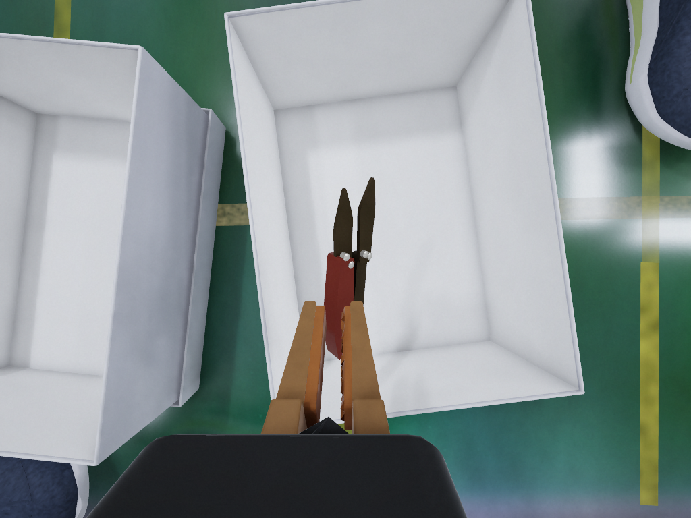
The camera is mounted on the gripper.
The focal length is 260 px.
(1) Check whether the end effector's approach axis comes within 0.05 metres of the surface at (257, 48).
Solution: Nope.
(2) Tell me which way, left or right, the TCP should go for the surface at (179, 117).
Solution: Left.
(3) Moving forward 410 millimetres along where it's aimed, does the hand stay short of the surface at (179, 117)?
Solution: Nope.
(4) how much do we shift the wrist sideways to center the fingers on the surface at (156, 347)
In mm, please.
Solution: Left: 166 millimetres.
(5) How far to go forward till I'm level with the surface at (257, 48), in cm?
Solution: 22 centimetres.
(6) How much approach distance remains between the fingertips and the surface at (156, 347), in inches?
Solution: 3 inches.
